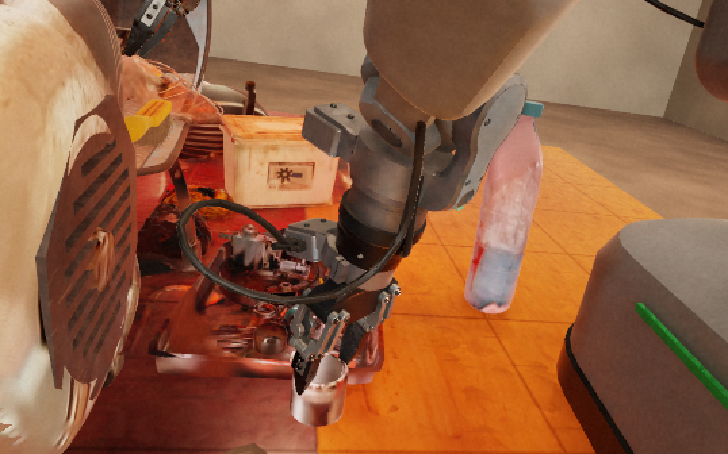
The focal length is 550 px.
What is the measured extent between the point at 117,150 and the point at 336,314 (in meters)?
0.20

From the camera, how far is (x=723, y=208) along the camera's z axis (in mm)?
1721

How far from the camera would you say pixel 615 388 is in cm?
55.3

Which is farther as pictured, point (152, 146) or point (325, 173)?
point (325, 173)

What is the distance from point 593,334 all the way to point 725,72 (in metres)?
0.31

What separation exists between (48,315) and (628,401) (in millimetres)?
502

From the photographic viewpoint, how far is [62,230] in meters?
0.25

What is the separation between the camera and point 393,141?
1.194ft

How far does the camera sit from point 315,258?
46.3 cm

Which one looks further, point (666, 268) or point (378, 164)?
point (666, 268)

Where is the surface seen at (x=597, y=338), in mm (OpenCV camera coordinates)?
(253, 121, 598)

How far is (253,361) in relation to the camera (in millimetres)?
646

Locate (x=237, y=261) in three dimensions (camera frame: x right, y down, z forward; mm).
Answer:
(-207, 56, 894)

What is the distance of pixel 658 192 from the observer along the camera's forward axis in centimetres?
180.1

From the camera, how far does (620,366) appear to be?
54.8cm

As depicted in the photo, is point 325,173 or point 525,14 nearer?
point 525,14

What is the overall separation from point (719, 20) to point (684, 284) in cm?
22.8
